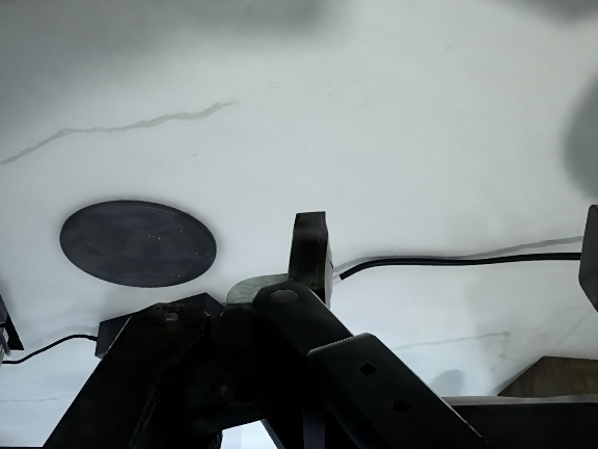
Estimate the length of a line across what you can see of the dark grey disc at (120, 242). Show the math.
Physical size ≈ 11.2 cm
Endpoints: (59, 238), (216, 249)
Apparent size = sqrt((216 - 59)^2 + (249 - 238)^2) = 157 px
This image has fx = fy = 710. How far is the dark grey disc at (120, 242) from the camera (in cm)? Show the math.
Distance = focal length * physical size / apparent size = 710 * 11.2 / 157 = 50.6 cm
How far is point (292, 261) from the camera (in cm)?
14.4
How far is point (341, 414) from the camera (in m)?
0.095
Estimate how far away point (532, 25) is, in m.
0.364
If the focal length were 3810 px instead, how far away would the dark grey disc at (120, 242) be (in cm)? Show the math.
Distance = focal length * physical size / apparent size = 3810 * 11.2 / 157 = 271.8 cm
